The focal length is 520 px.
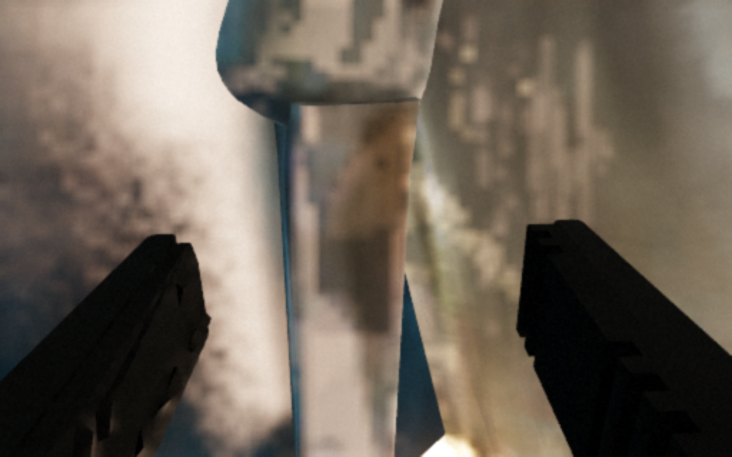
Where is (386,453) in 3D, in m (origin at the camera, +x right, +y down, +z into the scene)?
(0.004, 0.047, 0.109)

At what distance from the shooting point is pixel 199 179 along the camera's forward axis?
0.360ft

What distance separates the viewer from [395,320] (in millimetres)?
97

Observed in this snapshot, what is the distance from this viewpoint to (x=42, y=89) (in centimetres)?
9.1

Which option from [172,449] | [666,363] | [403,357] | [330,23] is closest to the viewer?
[666,363]

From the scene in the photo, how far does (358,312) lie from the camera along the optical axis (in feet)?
0.309

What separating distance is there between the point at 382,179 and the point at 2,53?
67 millimetres

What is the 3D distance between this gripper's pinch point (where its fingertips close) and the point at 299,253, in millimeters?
22

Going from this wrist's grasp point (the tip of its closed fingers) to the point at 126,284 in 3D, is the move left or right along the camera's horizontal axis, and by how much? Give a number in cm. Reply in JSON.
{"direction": "left", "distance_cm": 2.6}

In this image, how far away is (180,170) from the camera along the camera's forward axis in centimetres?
10.7

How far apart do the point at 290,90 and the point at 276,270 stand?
0.053 metres

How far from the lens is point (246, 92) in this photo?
3.27 inches

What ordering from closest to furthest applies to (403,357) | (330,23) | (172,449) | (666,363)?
(666,363) < (330,23) < (172,449) < (403,357)

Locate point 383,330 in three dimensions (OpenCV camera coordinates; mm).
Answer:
(3, 19, 97)

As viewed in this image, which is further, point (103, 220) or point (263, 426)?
point (263, 426)

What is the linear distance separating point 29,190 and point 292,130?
0.160 feet

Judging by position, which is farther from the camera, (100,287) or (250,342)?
(250,342)

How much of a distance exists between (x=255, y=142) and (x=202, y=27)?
0.085ft

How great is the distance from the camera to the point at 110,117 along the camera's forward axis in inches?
3.87

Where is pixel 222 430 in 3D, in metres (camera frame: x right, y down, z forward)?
(-0.032, 0.045, 0.114)

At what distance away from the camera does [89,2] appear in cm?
9.6

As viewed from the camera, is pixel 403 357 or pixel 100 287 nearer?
pixel 100 287

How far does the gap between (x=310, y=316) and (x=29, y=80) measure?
64 mm

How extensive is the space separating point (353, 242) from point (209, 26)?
5.9 centimetres

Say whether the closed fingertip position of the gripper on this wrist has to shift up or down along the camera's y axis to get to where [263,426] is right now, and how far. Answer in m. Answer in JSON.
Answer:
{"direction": "down", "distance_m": 0.039}

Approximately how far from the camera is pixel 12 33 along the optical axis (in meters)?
0.088

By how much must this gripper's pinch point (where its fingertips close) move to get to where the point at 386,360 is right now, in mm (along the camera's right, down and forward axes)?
(4, 18, 30)
